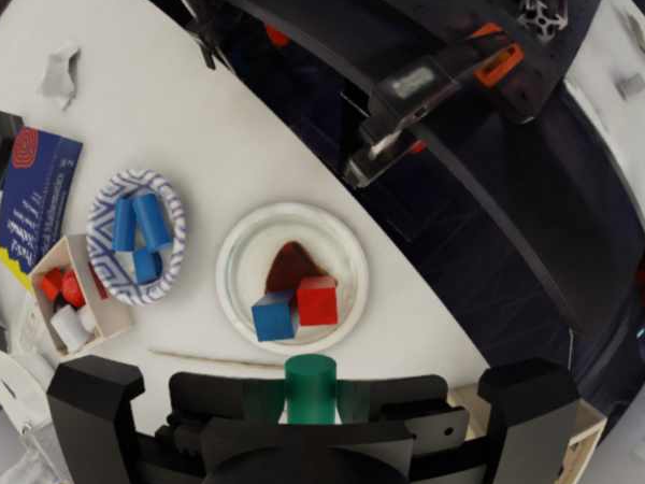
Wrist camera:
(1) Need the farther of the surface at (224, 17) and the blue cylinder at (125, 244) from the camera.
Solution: The blue cylinder at (125, 244)
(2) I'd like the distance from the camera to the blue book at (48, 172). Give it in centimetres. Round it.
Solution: 25 cm
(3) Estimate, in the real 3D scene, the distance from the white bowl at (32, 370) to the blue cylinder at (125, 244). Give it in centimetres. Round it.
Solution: 33 cm
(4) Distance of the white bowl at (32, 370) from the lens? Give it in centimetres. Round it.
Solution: 26 cm
